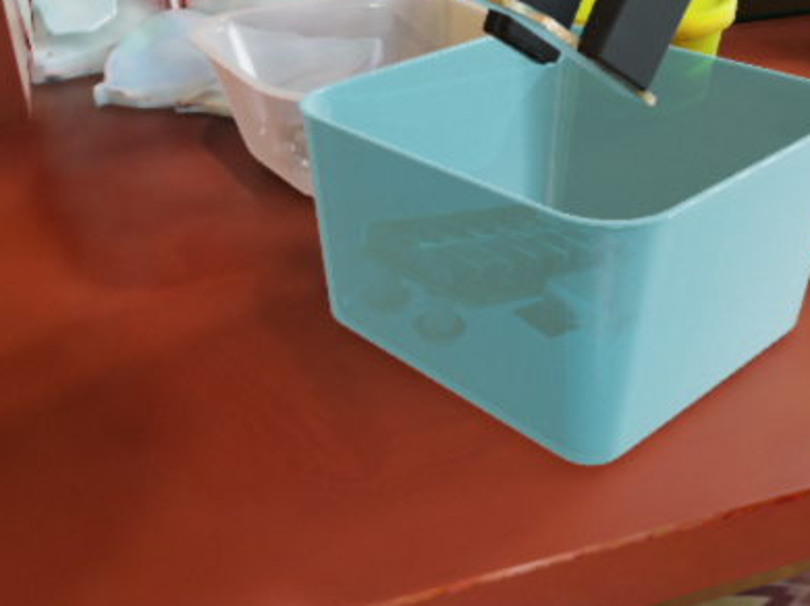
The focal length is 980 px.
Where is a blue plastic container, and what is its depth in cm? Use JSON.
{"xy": [474, 274], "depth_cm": 21.1}
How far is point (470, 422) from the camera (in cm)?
23.4
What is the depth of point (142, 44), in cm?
45.1
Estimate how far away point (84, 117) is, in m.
0.41
